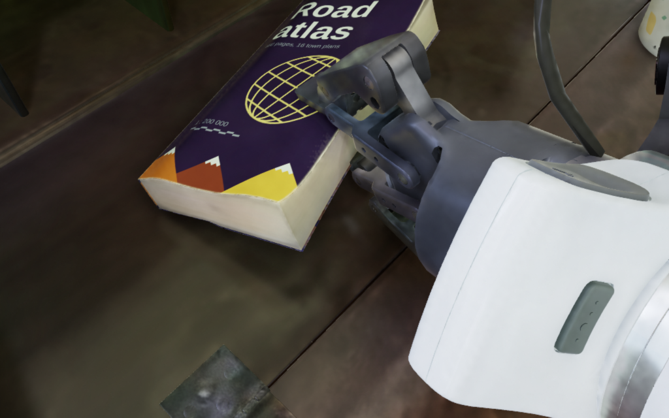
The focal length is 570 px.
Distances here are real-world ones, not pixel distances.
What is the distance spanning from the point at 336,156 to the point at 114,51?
8.32 inches

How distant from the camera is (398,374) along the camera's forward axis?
0.966 ft

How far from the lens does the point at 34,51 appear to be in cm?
41.2

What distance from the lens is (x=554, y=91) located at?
0.178 meters

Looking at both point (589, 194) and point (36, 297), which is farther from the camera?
point (36, 297)

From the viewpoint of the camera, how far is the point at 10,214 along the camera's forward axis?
339 mm

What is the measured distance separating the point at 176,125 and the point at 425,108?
206 millimetres

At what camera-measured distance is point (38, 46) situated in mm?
415

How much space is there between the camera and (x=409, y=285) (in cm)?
32.2

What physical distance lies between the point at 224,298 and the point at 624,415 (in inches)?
8.24

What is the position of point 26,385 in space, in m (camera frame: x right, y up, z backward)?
(-0.152, -0.087, -0.284)

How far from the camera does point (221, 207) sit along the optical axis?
0.301 metres

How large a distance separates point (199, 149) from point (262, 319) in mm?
100

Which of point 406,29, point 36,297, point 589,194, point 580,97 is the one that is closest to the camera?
point 589,194

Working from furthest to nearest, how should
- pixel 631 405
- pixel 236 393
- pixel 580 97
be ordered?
pixel 580 97 > pixel 236 393 > pixel 631 405

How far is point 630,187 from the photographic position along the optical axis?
0.491 ft

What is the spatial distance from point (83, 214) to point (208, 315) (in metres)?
0.102

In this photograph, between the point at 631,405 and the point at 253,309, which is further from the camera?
the point at 253,309

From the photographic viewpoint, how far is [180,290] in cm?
31.5

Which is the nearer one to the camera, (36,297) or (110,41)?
(36,297)

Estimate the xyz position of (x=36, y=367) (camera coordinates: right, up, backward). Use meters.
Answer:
(-0.150, -0.080, -0.289)

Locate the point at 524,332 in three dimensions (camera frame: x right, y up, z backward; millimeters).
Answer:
(47, -31, -143)
